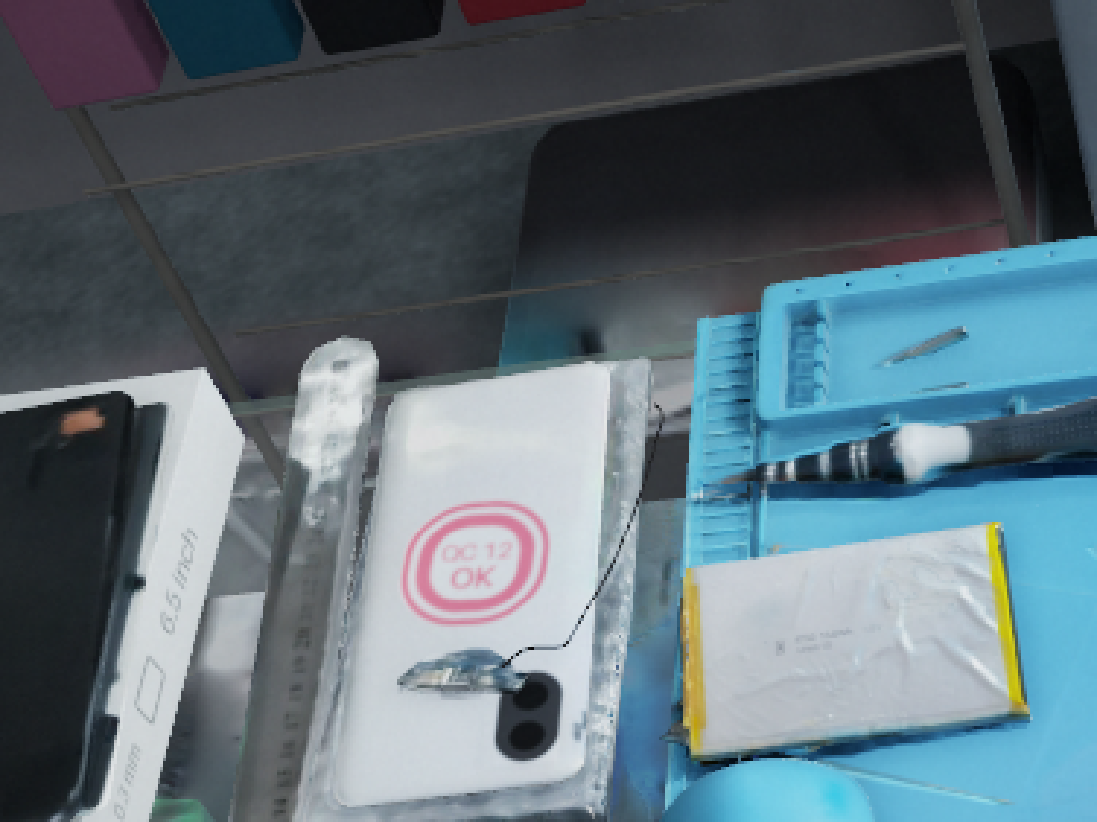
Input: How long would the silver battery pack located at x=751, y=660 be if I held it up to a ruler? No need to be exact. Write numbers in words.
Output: Nine centimetres
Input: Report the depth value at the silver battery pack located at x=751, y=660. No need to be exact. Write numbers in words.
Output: Seventy centimetres
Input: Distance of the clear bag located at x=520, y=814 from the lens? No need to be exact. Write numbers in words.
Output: Sixty-nine centimetres
